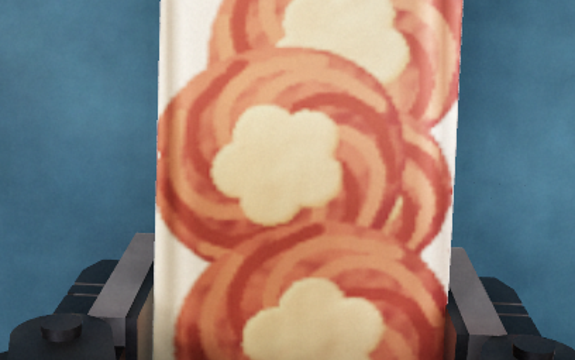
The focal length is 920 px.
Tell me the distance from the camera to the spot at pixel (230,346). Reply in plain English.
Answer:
That's 0.127 m.
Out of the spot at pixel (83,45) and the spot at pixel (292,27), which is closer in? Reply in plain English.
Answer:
Should be the spot at pixel (292,27).
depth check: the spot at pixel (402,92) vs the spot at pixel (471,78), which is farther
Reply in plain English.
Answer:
The spot at pixel (471,78) is deeper.
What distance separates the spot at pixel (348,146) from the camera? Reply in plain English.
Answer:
It's 0.126 m away.
